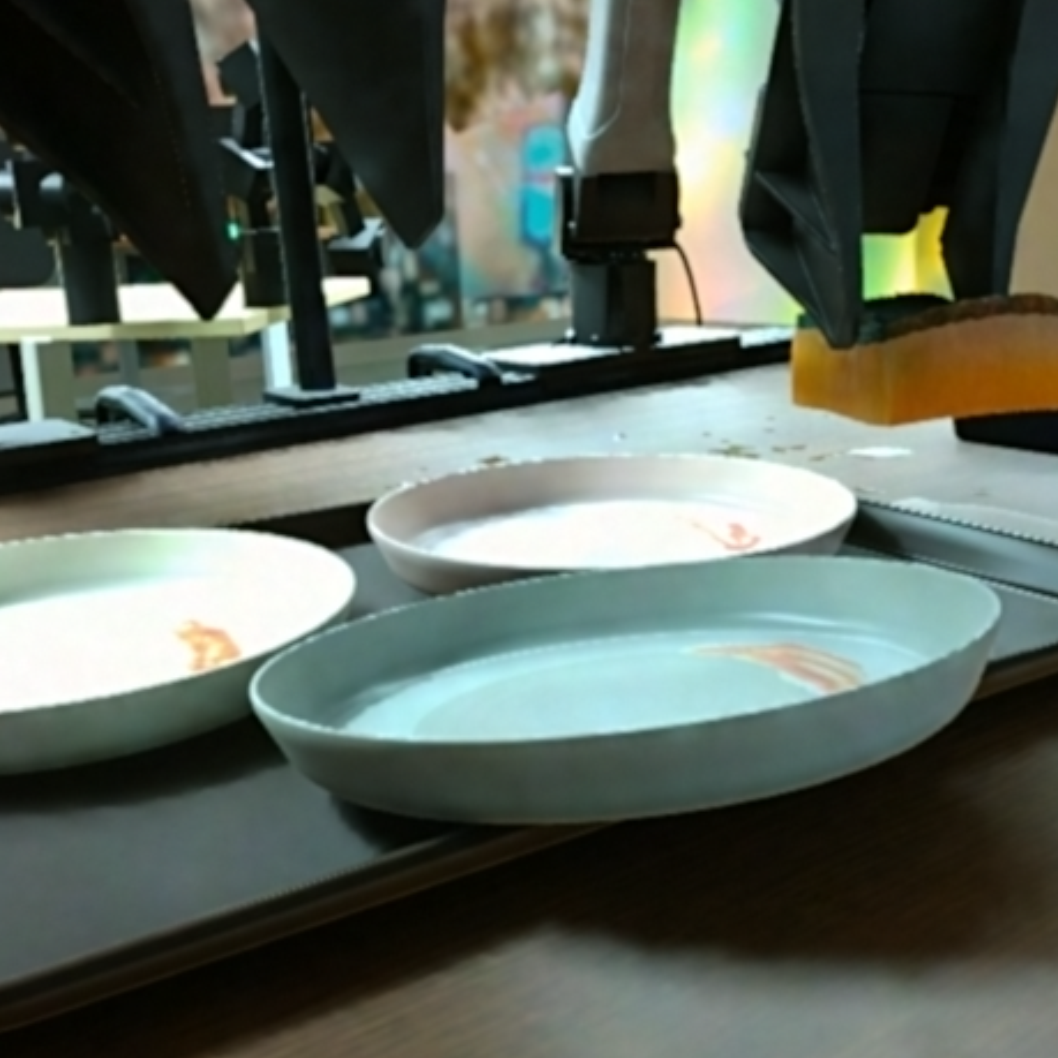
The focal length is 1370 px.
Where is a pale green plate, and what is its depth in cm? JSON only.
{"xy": [522, 692], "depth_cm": 37.7}
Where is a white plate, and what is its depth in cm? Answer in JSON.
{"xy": [61, 632], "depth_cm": 46.0}
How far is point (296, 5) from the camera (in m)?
0.27
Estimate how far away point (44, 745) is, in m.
0.34
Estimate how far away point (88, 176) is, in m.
0.24
